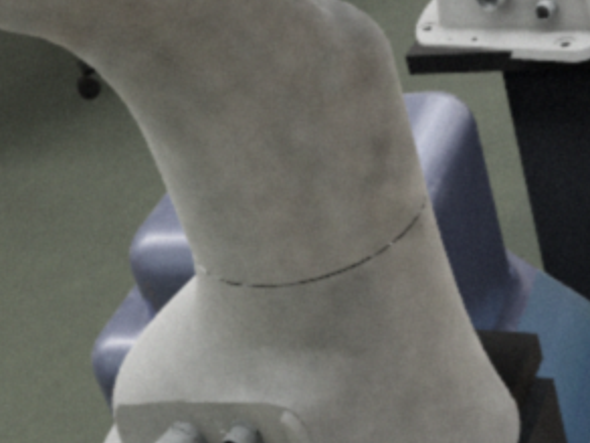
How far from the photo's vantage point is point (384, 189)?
521mm

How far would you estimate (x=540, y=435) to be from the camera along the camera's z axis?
646 mm

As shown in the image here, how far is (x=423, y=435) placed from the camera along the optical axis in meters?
0.570

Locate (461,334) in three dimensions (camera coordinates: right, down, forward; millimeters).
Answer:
(77, 52, 583)

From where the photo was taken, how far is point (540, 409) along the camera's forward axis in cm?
64.7

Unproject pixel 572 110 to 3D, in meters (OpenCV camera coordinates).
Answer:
(0.219, -0.088, 0.986)

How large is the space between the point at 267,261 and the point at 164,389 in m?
0.113

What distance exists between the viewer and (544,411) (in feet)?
2.138

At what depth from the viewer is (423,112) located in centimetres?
88.4

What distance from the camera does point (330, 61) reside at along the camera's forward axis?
0.482 m

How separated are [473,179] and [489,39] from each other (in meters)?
0.143

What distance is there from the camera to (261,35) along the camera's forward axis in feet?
1.500

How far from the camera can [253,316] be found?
0.544 metres

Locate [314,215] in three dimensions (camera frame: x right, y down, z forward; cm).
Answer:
(0.8, -0.3, 50.9)

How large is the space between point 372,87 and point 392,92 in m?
0.018

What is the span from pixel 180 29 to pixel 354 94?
0.282 feet
